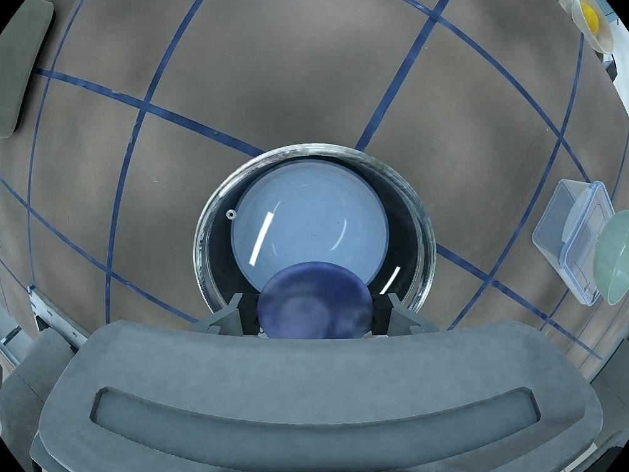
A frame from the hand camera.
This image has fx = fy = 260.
Estimate how far from the lens the spot at pixel (164, 271) is.
29.0 cm.

Distance, the spot at pixel (210, 68) to the spot at pixel (551, 285)?
58.9 cm.

Checking: how far is the spot at pixel (46, 146) from the spot at pixel (58, 242)?
15.8 cm.

